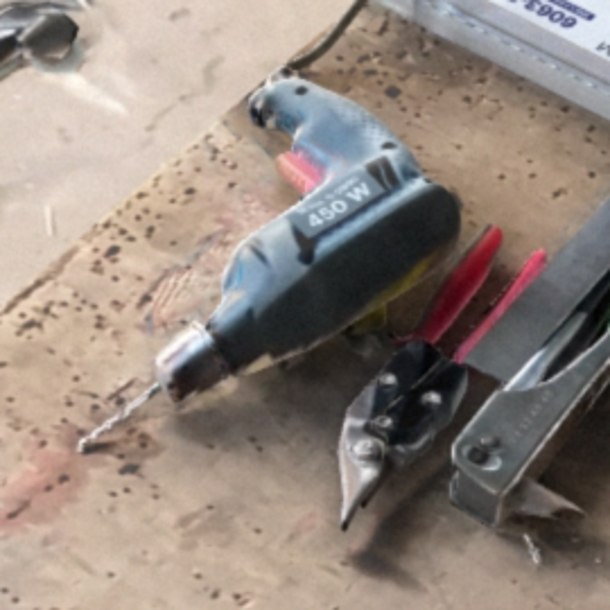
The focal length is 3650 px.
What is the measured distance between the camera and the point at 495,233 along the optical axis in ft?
6.693

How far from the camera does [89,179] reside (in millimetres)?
3346

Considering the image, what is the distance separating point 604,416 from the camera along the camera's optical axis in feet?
6.472

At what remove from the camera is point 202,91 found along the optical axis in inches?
135.38

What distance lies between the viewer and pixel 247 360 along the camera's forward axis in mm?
1959

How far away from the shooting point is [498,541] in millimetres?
1906

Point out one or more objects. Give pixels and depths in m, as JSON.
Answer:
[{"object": "red handled tin snips", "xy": [414, 416], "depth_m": 1.940}]

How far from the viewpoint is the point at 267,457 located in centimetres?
194.4

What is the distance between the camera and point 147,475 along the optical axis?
193.3 centimetres

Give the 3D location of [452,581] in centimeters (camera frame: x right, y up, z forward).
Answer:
(7.7, -14.3, 188.5)
